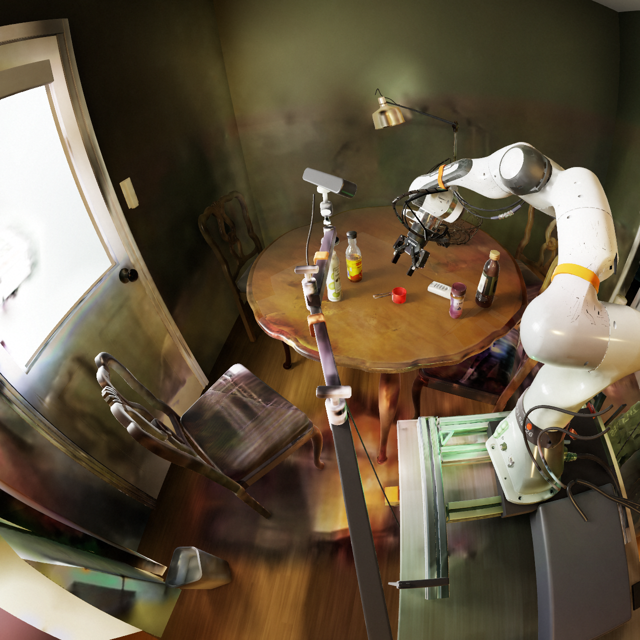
The camera sees the dark sauce bottle at 489,284 at a depth of 92.9 centimeters.
In camera coordinates, the wooden chair at 242,454 has a depth of 99.9 centimeters.
The camera's distance to the lamp fixture at 394,116 is greater than its distance to the point at 250,299 by 37.7 centimeters.
